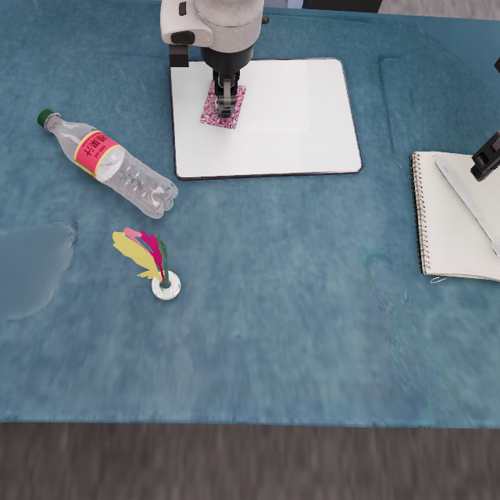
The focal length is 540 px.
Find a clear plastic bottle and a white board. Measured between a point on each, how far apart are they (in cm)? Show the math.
Clear plastic bottle: at (149, 182), depth ≈ 76.6 cm
White board: at (285, 129), depth ≈ 87.9 cm
Offset across the image ≈ 22.6 cm
Depth offset = 87.9 - 76.6 = 11.3 cm
Distance = √(offset across the image² + depth offset²) = √(22.6² + 11.3²) = 25.3 cm
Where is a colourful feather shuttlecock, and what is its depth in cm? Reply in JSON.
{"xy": [166, 291], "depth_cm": 75.7}
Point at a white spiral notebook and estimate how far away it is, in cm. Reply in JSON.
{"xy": [441, 232], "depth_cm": 82.1}
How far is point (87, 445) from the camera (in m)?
1.377
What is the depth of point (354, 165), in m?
0.862
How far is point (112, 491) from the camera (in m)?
1.342
